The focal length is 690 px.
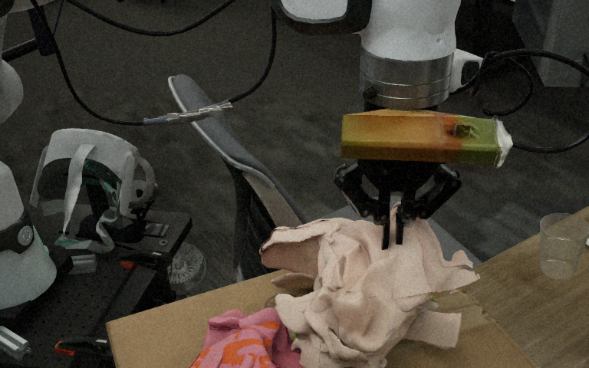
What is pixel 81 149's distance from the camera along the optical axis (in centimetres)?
125.5

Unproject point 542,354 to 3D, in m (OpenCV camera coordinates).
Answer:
(0.420, 0.289, 1.167)

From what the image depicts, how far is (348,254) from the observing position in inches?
30.02

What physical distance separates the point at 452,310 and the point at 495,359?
0.307 feet

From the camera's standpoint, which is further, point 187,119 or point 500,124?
point 187,119

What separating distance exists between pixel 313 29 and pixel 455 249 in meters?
1.147

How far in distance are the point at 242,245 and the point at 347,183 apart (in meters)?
1.064

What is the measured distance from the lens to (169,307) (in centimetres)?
93.8

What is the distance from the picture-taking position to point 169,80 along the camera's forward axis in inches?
56.01

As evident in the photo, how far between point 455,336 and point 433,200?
0.165 m

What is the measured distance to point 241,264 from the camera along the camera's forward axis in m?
1.731

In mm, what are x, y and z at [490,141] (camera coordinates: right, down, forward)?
(166, -36, 584)

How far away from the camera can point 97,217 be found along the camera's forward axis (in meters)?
1.397

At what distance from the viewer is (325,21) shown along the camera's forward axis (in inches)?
24.11

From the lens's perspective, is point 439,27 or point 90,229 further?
point 90,229

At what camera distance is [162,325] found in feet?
2.982

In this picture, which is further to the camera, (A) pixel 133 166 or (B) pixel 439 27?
(A) pixel 133 166
